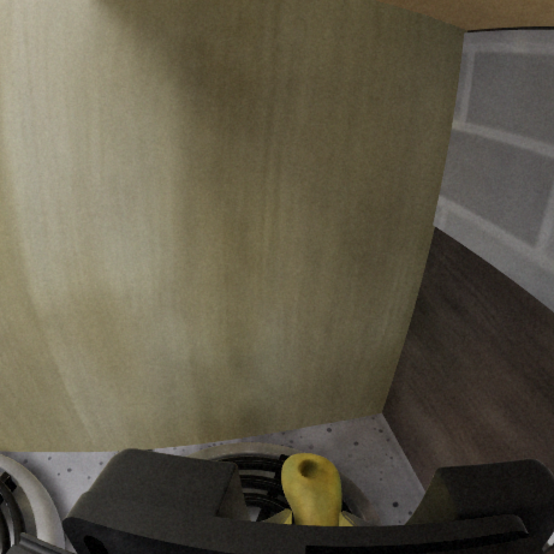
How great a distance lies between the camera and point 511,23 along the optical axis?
9.3cm

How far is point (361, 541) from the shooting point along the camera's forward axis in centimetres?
3.1

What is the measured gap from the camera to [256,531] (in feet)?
0.109

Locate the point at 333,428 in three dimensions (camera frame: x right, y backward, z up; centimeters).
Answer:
(3.6, -21.7, -9.7)

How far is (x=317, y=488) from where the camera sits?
0.138 metres

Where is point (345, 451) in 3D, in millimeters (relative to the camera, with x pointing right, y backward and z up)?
(41, -200, -105)

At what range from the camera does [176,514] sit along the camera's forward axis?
0.035m

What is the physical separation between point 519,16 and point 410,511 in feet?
0.769

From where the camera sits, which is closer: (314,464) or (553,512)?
(553,512)

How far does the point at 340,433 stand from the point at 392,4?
0.761 ft

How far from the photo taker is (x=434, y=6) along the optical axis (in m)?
0.103

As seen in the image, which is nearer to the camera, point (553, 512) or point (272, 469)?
point (553, 512)

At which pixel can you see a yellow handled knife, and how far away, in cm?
(320,506), 13.0 cm

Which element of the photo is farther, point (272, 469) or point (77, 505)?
point (272, 469)

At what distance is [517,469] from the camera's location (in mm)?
40

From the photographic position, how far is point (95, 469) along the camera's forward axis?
17.5 centimetres

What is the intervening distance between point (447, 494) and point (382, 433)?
193 mm
